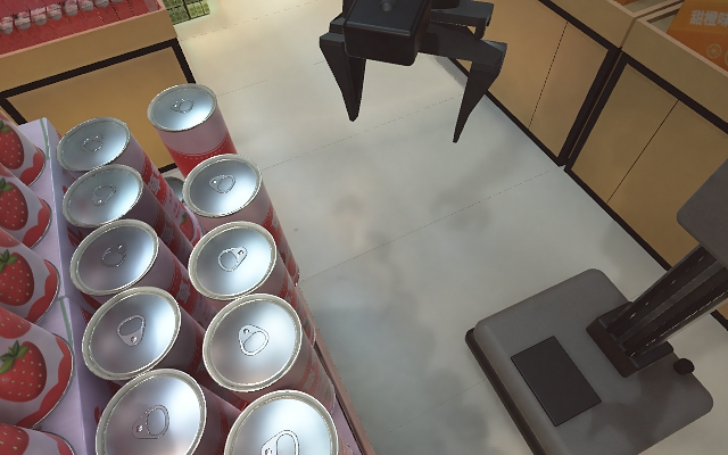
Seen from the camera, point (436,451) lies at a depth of one hundred twenty-seven centimetres.
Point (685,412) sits one hundred twelve centimetres from the camera.
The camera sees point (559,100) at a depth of one hundred seventy centimetres.
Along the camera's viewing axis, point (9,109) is one hundred forty-four centimetres out.
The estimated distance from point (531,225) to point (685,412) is seventy-seven centimetres.
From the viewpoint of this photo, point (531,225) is one hundred sixty-nine centimetres away.
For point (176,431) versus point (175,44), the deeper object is point (175,44).
